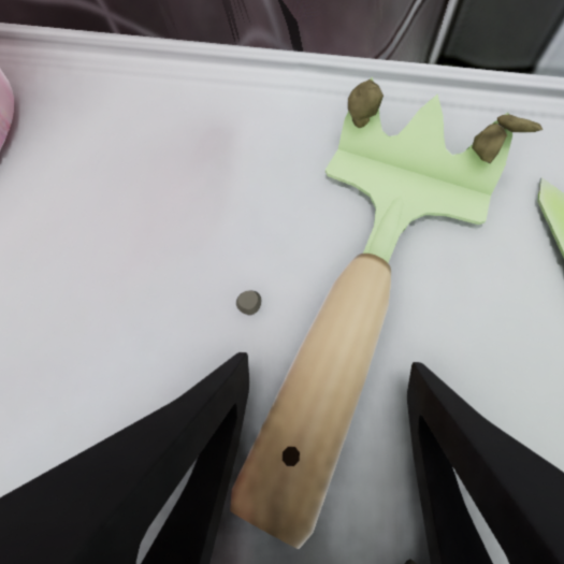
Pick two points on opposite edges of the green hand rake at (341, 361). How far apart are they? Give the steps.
Real size ~ 15.3 cm
Edges: (274, 536), (440, 104)
Size in pixels = sqrt((440 - 274)**2 + (536 - 104)**2) = 463 px
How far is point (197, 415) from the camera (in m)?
0.073
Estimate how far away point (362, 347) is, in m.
0.107
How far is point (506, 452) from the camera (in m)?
0.065
